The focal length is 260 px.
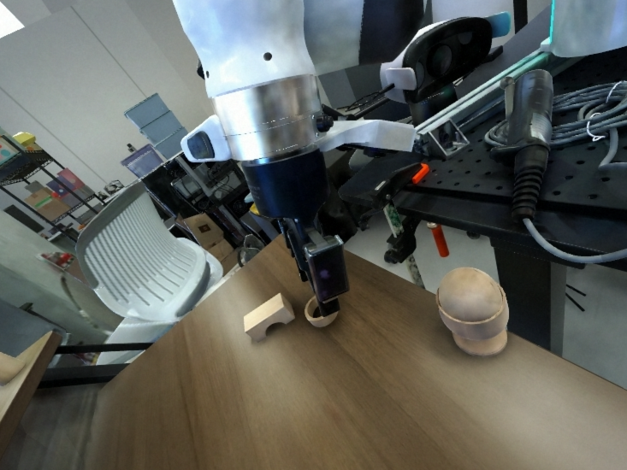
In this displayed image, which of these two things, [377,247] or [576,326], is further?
[377,247]

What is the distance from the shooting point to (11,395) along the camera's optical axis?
290mm

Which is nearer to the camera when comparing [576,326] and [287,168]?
[287,168]

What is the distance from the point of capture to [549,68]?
39.9 centimetres

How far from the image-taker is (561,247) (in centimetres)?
22.3

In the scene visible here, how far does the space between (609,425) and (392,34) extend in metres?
0.31

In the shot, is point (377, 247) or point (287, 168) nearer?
point (287, 168)

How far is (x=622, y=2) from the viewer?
281mm

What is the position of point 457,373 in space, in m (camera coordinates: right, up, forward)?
(0.119, -0.115, 0.209)

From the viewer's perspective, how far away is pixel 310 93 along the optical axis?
0.634 feet

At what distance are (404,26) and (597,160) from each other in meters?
0.23

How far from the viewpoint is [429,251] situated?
3.995 ft

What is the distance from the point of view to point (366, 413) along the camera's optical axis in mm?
220

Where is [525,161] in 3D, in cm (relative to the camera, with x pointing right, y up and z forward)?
(21.6, 7.5, 25.8)

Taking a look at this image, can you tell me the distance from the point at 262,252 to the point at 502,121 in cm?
45.8

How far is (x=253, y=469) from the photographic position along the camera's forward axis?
0.23 meters

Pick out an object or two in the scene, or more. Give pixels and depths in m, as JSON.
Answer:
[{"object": "wooden egg cup", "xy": [482, 344], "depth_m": 0.207}, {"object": "vr headset", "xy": [440, 49], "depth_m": 0.467}, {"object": "wooden arch block", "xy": [282, 308], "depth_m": 0.331}]

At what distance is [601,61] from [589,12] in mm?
109
